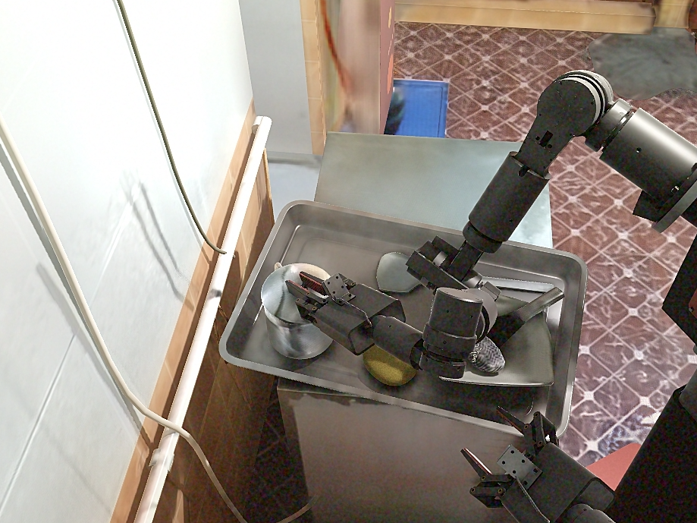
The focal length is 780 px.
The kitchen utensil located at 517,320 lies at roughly 1.36 meters from the camera.
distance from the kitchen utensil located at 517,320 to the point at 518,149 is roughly 0.49 meters
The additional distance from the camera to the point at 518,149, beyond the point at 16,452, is 0.88 meters.
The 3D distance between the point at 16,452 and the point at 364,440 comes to 0.75 meters.
